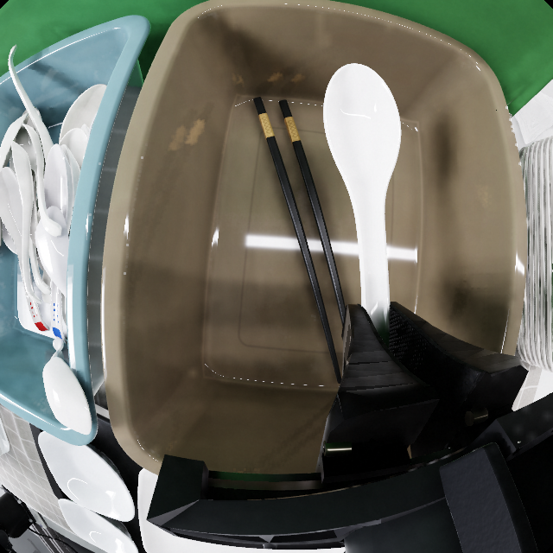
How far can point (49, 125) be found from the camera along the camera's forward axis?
18.9 cm

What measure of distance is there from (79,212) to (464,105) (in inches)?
10.15

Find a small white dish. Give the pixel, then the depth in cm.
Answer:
[99, 480], 19.7 cm

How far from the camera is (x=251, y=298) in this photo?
0.636 ft

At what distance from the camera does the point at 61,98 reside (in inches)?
6.20

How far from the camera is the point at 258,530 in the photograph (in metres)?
0.032

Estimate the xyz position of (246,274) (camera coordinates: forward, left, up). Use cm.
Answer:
(19.4, 2.2, 0.2)

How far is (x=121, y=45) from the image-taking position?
121mm

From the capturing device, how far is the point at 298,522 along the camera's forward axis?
32 mm

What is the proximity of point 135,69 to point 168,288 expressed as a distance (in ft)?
0.527

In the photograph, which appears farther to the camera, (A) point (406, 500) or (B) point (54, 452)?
(B) point (54, 452)

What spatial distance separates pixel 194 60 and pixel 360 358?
18.5cm

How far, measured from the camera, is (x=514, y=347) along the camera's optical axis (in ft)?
0.350

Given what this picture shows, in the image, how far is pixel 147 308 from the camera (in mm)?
126

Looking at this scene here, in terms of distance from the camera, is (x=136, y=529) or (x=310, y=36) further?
(x=136, y=529)

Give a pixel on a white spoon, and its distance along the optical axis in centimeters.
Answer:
(349,132), 12.0 centimeters

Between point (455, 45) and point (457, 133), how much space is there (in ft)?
0.227

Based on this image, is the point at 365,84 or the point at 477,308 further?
the point at 477,308

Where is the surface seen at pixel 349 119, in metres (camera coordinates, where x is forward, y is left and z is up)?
(0.119, -0.038, 0.082)
